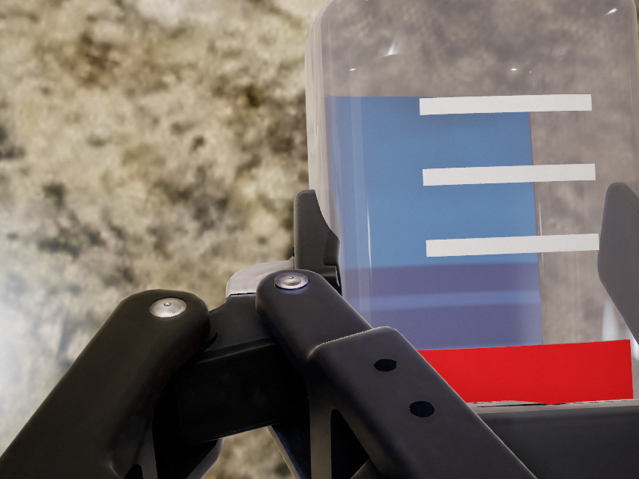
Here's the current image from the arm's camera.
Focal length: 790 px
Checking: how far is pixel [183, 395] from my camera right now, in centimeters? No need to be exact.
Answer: 12
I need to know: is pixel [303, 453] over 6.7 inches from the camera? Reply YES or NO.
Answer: NO
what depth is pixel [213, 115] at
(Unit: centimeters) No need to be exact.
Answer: 20
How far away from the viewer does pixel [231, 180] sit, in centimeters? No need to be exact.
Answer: 20
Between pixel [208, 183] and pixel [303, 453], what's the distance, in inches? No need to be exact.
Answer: 4
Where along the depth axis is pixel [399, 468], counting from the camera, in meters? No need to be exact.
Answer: 0.08
